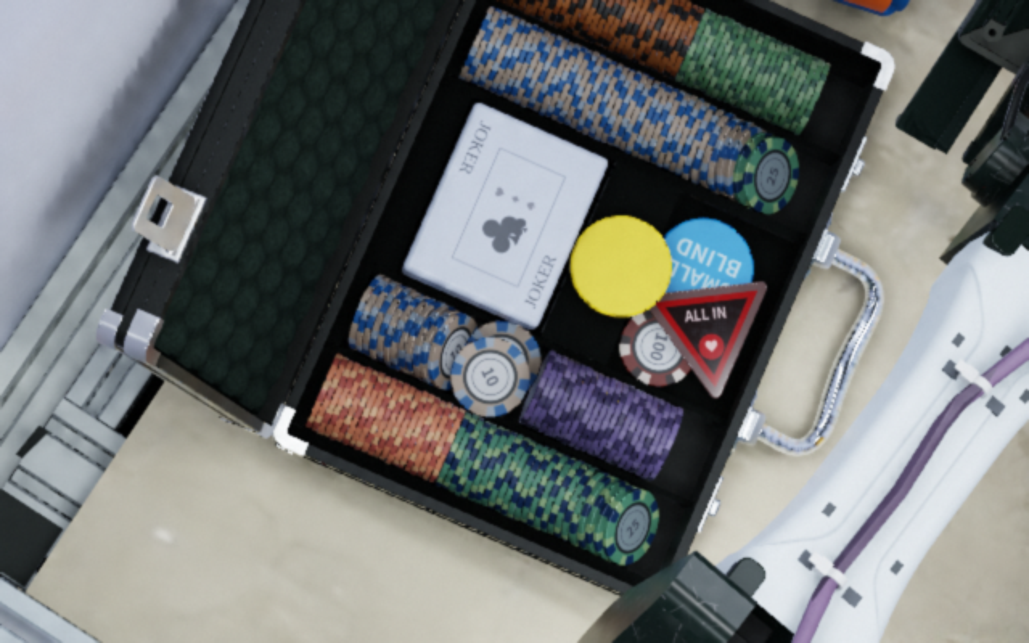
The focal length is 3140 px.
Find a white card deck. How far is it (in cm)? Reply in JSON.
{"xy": [532, 190], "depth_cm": 153.5}
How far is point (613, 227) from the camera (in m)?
1.541
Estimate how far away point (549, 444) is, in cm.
153.6
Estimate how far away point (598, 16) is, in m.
1.539
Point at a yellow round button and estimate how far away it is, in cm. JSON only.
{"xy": [632, 266], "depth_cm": 153.9}
